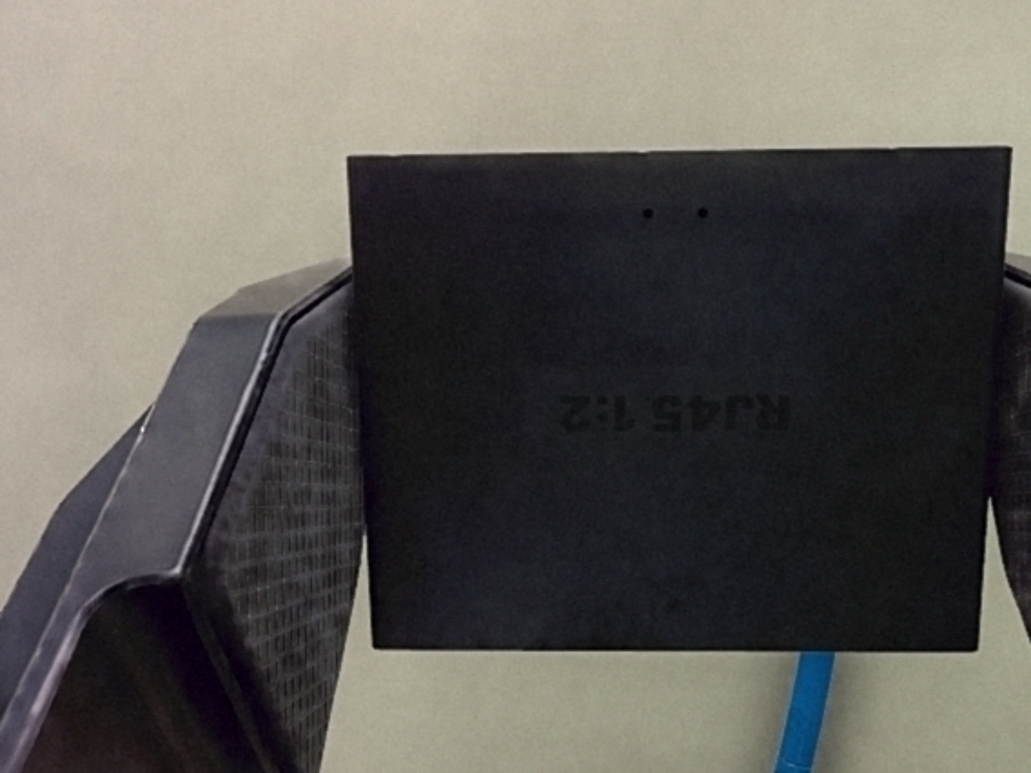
> Tell me which of the blue ethernet cable at [797, 739] and the small black box at [775, 420] is more distant from the lens.
The blue ethernet cable
> How wide is the small black box at [775, 420] from the gripper's point of view? (in inches) No need to be exact. Spell it out.
Two inches
> Length of the straight line joining the small black box at [775, 420] and the blue ethernet cable at [797, 739]? (in inches) No need to be exact. Spell it out.
Three inches
